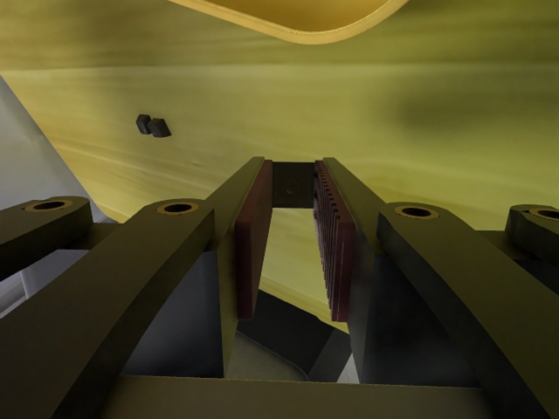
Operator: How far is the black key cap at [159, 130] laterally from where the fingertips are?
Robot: 12.8 centimetres left, approximately.
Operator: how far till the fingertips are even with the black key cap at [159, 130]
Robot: About 19.9 centimetres along the axis.
